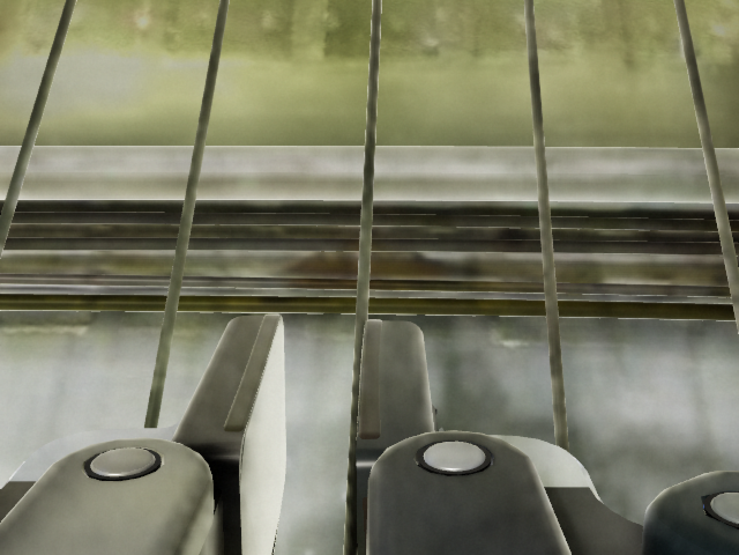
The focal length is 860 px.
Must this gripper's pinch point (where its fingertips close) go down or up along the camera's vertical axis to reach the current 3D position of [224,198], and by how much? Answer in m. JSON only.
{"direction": "up", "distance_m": 0.030}

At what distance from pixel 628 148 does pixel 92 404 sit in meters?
0.113

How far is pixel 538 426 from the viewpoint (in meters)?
0.166

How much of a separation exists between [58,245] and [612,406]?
0.113 m

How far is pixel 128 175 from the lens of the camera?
155 millimetres

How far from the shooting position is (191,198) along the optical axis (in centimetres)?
11.5

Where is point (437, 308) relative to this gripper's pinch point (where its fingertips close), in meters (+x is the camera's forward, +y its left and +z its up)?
(0.063, -0.019, 0.009)

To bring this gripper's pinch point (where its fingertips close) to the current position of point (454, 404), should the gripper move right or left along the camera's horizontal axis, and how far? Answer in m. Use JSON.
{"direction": "right", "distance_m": 0.022}

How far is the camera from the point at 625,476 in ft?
0.529

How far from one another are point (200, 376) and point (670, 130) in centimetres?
12.3

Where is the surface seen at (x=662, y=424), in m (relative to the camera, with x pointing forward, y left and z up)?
(0.166, -0.057, -0.029)

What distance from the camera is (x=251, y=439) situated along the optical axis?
0.074 metres

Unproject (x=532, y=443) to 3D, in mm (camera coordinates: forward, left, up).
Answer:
(75, -14, -15)

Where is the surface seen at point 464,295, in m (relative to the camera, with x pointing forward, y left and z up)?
(0.174, -0.019, -0.004)

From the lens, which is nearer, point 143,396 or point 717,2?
point 143,396

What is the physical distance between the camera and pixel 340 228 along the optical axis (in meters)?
0.169

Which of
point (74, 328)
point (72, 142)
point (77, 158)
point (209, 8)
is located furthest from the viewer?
point (209, 8)

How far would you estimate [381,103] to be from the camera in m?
0.207

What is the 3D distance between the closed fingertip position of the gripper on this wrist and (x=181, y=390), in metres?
0.071

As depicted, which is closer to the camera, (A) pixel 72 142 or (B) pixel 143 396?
(B) pixel 143 396

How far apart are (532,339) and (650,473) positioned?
1.35 inches

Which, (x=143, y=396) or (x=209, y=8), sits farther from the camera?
(x=209, y=8)

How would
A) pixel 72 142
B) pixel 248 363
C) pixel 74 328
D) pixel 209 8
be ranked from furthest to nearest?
pixel 209 8, pixel 72 142, pixel 74 328, pixel 248 363

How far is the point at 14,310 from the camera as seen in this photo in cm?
17.0

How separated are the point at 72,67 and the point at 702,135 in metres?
0.155

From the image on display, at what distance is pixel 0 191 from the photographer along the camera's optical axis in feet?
0.516

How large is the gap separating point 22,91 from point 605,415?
6.10 inches
